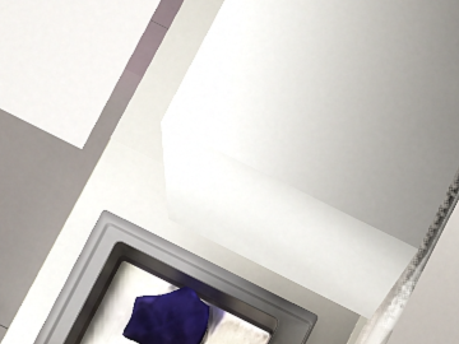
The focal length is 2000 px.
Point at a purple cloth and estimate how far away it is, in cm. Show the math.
Location: (143, 328)
Edge pixels: (125, 327), (208, 315)
Size in the image = √((208 - 125)² + (327 - 315)²) = 84 px
True size ≈ 16.7 cm
Distance = focal length × true size / size in the image = 2000 × 16.7 / 84 = 397.6 cm
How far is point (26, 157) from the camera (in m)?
4.669
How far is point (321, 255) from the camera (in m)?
2.701
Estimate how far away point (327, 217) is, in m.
2.439
